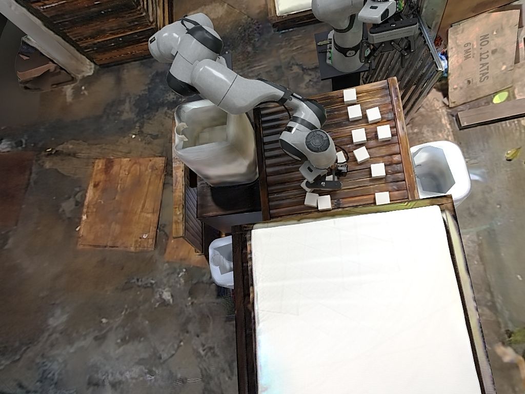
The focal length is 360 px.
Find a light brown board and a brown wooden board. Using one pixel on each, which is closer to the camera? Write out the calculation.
Light brown board: pixel (476, 70), depth ≈ 179.9 cm
Brown wooden board: pixel (113, 180), depth ≈ 231.6 cm
Comparison: 179.9 < 231.6
Answer: light brown board
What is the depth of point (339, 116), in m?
1.451
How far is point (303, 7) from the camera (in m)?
2.222
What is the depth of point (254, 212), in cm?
163.4
